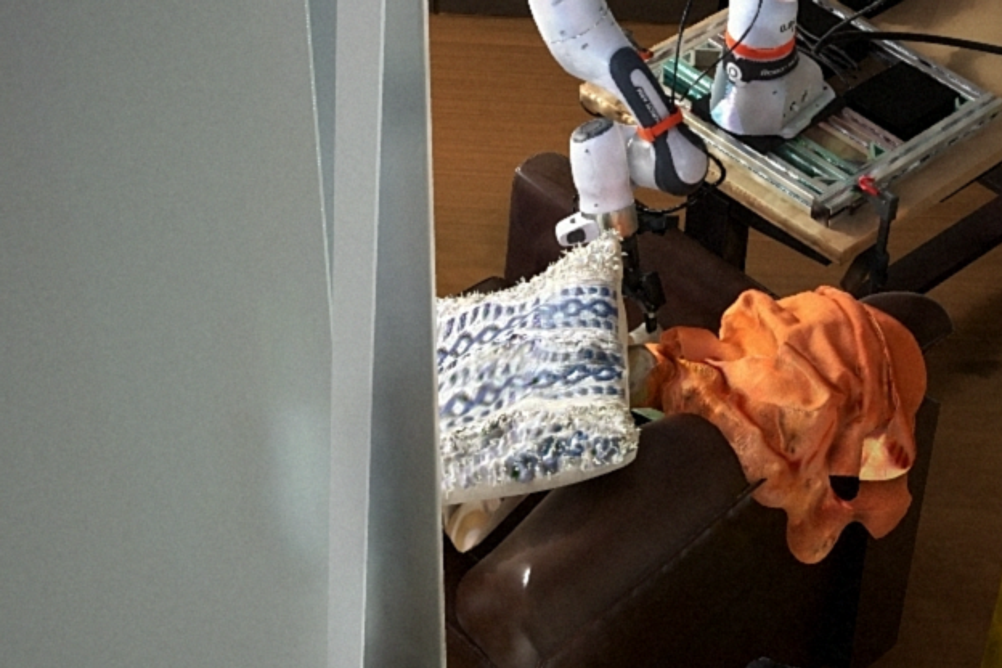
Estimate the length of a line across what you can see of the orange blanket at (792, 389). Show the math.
Physical size ≈ 37.5 cm
Endpoints: (721, 325), (911, 496)
Size in pixels = √((911 - 721)² + (496 - 325)²) = 256 px
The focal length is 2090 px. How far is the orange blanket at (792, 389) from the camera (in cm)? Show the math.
Distance from the camera = focal length × physical size / size in pixels = 2090 × 37.5 / 256 = 306.2 cm
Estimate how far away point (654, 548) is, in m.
2.771
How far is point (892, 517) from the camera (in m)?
2.980
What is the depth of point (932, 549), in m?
3.894
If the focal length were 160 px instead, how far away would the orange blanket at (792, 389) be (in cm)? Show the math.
Distance from the camera = focal length × physical size / size in pixels = 160 × 37.5 / 256 = 23.4 cm
